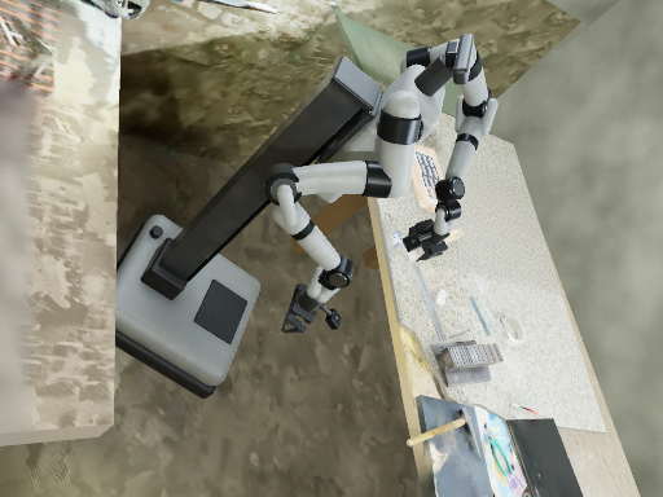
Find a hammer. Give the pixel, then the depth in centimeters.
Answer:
[464, 414], 198.8 centimeters

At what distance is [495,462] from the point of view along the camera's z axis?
2037 millimetres

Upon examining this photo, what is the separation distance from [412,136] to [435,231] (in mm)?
440

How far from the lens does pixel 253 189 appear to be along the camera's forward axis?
6.981 feet

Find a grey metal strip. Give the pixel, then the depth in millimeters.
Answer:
(420, 277), 2220 millimeters

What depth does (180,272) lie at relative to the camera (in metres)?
2.433

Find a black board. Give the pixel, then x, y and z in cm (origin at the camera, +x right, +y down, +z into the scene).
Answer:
[550, 478], at (61.0, 63.9, 212.5)

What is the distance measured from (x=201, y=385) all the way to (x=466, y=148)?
1.154 metres

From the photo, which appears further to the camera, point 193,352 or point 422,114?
point 193,352

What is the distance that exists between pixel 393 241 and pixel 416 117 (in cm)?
56.7

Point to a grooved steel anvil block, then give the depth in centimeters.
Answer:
(460, 356), 204.2 centimeters

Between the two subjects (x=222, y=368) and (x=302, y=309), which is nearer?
(x=302, y=309)

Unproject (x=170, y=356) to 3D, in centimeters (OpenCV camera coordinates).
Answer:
(-51.3, 34.4, 243.3)

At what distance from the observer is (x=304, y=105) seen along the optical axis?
1942mm

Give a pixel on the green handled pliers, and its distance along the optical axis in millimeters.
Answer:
(490, 434), 2067 millimeters

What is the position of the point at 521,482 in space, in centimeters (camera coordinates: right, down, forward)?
(51.2, 63.0, 206.1)

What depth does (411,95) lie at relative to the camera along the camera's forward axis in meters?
1.724

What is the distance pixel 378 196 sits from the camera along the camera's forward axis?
5.954 ft

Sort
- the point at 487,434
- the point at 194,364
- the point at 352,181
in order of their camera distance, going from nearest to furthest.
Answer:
the point at 352,181 < the point at 487,434 < the point at 194,364

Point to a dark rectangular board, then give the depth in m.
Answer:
(455, 475), 1.891 m

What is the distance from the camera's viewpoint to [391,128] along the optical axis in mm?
1728

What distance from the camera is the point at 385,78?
8.772 feet

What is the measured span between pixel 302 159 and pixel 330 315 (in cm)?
42.1
